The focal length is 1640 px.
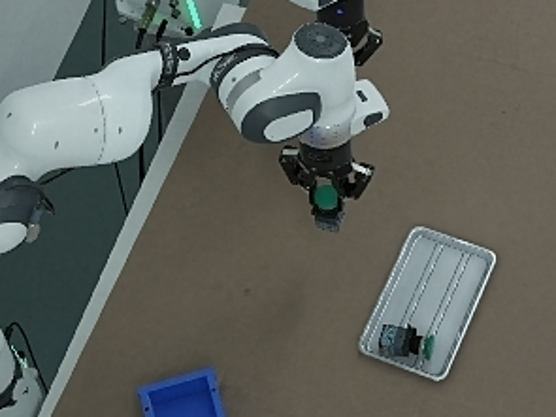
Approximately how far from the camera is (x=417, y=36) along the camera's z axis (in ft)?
9.058

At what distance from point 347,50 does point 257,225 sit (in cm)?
53.4

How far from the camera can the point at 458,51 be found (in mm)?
2739

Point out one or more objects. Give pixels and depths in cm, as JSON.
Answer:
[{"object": "silver metal tray", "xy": [453, 278], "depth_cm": 252.1}, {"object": "green button", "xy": [400, 338], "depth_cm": 244.3}, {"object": "blue plastic bin", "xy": [191, 406], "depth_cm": 244.6}]

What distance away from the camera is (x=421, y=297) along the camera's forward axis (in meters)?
2.511

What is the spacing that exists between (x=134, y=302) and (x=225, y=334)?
0.504ft

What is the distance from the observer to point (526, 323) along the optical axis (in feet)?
8.124

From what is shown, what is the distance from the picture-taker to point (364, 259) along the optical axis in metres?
2.553

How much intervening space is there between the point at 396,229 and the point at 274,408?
0.354 m

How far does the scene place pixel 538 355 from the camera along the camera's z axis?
2.448 m

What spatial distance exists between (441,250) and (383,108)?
373 millimetres

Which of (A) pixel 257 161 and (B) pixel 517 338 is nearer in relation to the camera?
(B) pixel 517 338

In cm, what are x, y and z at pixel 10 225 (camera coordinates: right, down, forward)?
(-32.0, 2.0, 197.4)

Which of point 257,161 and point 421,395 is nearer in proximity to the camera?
point 421,395

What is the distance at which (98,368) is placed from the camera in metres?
2.494

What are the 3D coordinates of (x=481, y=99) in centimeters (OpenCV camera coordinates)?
(33.6, -18.0, 268.7)

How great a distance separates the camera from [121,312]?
8.331 feet
